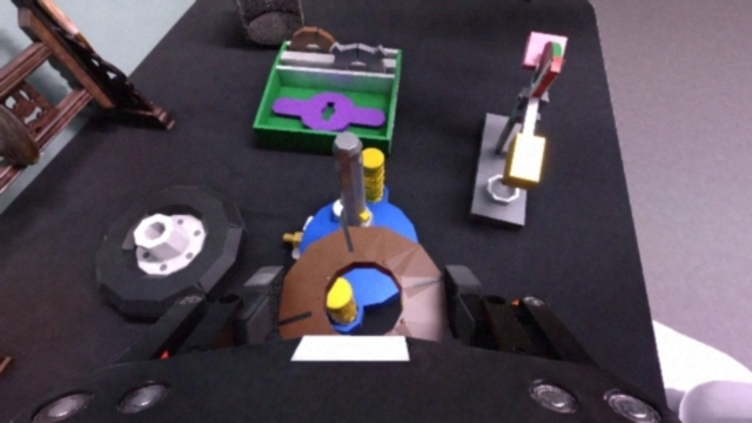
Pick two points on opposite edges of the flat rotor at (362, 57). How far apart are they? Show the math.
Physical size ≈ 5.1 cm
Edge pixels: (335, 55), (382, 59)
Apparent size = sqrt((382 - 335)^2 + (59 - 55)^2) = 47 px
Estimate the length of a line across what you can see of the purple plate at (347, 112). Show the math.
Physical size ≈ 11.9 cm
Edge pixels: (274, 112), (384, 112)
Apparent size = 384 - 274 = 110 px
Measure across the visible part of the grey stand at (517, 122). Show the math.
Physical size ≈ 16.7 cm
Edge pixels: (494, 224), (538, 33)
Apparent size = sqrt((538 - 494)^2 + (224 - 33)^2) = 196 px
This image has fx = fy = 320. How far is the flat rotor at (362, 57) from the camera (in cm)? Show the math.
Depth = focal length * physical size / apparent size = 320 * 5.1 / 47 = 34.7 cm
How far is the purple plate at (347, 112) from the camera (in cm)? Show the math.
Depth = focal length * physical size / apparent size = 320 * 11.9 / 110 = 34.6 cm
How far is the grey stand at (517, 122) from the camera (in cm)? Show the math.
Depth = focal length * physical size / apparent size = 320 * 16.7 / 196 = 27.3 cm
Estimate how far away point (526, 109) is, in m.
0.267
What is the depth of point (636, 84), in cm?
150.1
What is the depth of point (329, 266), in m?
0.116
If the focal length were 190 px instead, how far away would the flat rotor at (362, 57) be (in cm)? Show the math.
Depth = focal length * physical size / apparent size = 190 * 5.1 / 47 = 20.6 cm
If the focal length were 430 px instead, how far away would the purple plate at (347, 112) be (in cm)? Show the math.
Depth = focal length * physical size / apparent size = 430 * 11.9 / 110 = 46.5 cm
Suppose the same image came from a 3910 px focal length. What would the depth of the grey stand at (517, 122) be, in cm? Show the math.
Depth = focal length * physical size / apparent size = 3910 * 16.7 / 196 = 333.1 cm
